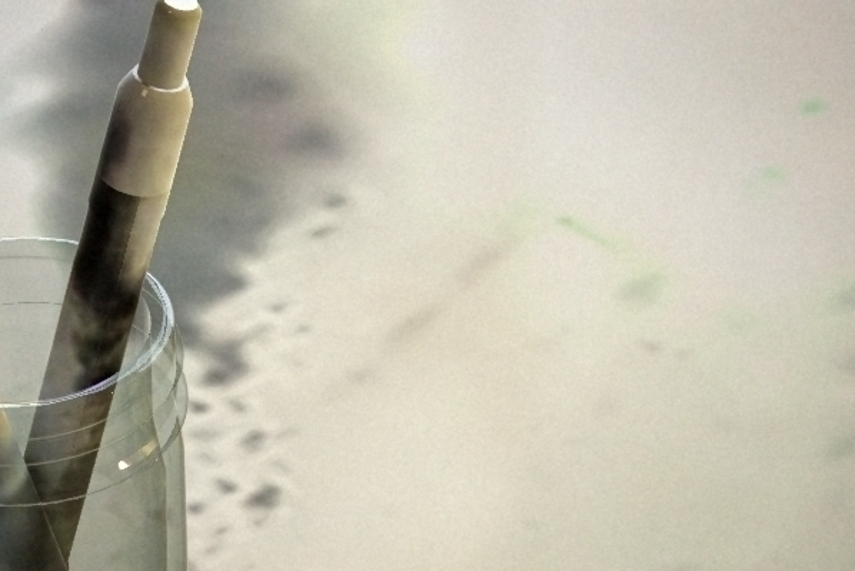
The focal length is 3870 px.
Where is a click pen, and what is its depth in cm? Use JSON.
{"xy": [125, 176], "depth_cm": 52.3}
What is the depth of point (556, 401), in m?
0.683
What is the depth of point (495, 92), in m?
0.762
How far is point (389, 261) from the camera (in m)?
0.718
